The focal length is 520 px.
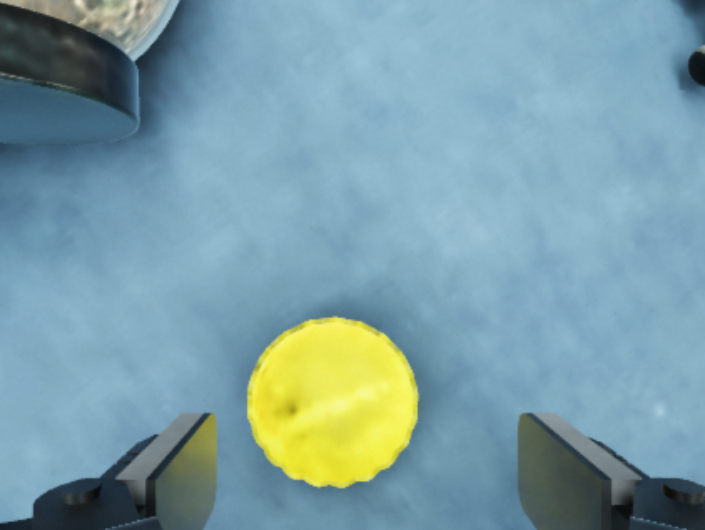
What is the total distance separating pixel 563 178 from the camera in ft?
0.54

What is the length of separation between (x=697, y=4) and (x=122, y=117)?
0.579ft

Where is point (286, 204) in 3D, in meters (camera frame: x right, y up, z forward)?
(-0.021, 0.019, 0.163)

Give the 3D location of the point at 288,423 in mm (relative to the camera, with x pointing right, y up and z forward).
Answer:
(-20, -49, 159)

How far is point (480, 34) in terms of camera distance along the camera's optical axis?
0.534ft

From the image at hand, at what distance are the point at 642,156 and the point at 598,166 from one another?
0.01m

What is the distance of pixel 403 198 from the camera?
0.16 metres

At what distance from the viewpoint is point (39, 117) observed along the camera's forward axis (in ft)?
0.42

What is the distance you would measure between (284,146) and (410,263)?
0.05 metres

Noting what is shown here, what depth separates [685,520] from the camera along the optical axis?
0.07 m

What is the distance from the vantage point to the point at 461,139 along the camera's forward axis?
164 millimetres

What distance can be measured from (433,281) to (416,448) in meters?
0.06

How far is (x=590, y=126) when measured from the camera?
165mm

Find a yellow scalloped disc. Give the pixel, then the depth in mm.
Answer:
(356,377), 164 mm

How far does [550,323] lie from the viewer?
0.17m
